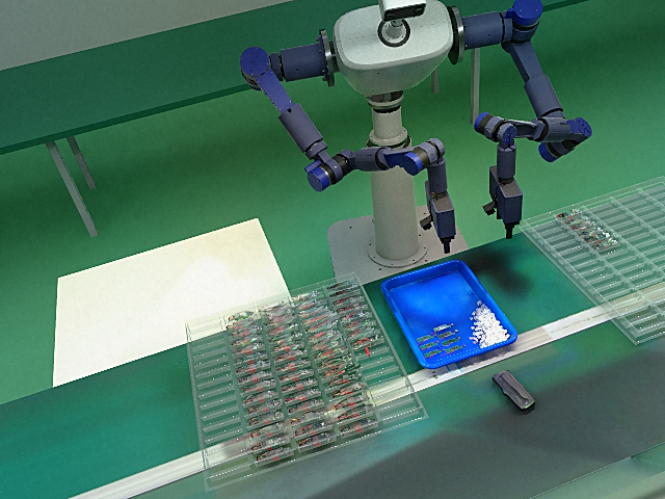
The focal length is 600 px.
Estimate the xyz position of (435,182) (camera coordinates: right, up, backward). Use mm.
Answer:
(257, 167, -1492)

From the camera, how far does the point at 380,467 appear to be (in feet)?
4.150

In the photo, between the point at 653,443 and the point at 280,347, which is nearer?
the point at 653,443

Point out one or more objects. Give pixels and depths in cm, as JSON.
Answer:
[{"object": "dark elongated block", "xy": [508, 385], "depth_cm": 135.8}, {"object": "blue tray", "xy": [418, 312], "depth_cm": 158.3}, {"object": "clear compartment tray", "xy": [640, 266], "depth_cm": 158.6}]

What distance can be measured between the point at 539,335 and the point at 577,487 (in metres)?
0.395

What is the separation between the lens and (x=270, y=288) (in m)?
1.773

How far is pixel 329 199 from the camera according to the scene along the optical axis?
3.380 m

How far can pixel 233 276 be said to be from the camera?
1.840m

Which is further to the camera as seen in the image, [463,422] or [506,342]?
[506,342]

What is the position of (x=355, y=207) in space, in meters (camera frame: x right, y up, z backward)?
(0.128, 0.230, -3.285)

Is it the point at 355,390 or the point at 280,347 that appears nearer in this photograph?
the point at 355,390

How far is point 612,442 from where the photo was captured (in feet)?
4.069

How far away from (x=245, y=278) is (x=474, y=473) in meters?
0.895

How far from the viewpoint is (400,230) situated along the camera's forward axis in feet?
7.581

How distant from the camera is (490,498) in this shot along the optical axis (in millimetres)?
1183

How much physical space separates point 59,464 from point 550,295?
4.143ft

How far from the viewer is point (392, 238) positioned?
91.97 inches

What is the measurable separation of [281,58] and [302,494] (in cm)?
117.1
